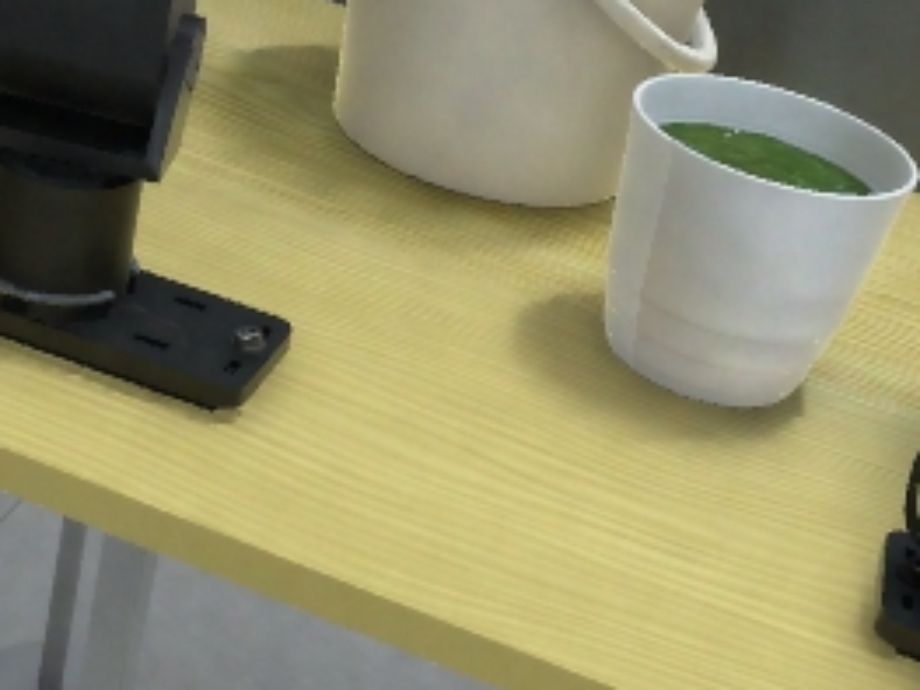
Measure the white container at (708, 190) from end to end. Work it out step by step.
Physical size ≈ 11.6 cm
Edges: (619, 183), (853, 300)
Size in pixels = √((853 - 619)² + (300 - 183)²) = 262 px
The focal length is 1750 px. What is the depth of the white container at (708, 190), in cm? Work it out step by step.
Depth = focal length · physical size / size in pixels = 1750 · 11.6 / 262 = 77.5 cm
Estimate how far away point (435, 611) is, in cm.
62.1
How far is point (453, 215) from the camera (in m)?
0.92
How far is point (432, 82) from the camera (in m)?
0.92
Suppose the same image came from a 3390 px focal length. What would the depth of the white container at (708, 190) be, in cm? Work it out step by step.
Depth = focal length · physical size / size in pixels = 3390 · 11.6 / 262 = 150.1 cm
